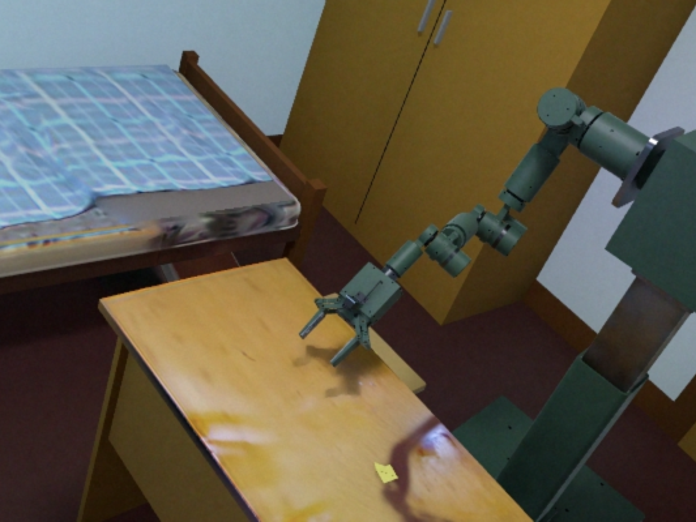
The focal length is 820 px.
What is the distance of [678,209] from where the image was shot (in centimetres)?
168.5

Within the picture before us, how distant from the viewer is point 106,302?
1.725 meters

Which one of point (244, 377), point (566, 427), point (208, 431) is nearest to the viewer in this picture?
point (208, 431)

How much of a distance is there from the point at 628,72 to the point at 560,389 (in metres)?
1.455

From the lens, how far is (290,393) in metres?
1.688

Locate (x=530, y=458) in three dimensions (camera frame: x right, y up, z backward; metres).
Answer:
(0.467, -0.505, -2.104)

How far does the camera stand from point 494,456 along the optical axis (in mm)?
2389

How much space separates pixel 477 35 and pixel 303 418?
183.5 centimetres

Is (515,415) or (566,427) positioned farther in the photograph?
(515,415)

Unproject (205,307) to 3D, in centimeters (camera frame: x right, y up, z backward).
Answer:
(-31.3, -10.2, -181.3)

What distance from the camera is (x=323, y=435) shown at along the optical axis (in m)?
1.626

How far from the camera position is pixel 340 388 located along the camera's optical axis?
1748mm

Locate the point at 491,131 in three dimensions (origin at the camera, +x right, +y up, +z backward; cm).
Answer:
(52.3, 47.3, -300.0)

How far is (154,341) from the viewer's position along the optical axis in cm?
168.0

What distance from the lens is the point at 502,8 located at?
2881mm

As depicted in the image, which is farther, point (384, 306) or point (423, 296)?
point (423, 296)

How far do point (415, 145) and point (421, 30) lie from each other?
44.3 cm

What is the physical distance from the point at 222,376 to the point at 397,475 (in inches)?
15.75

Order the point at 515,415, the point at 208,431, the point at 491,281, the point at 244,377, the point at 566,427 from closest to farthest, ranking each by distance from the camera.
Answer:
1. the point at 208,431
2. the point at 244,377
3. the point at 566,427
4. the point at 515,415
5. the point at 491,281

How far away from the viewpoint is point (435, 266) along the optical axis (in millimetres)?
3319

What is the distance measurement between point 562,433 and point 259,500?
889mm

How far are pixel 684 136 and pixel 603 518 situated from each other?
1.176m
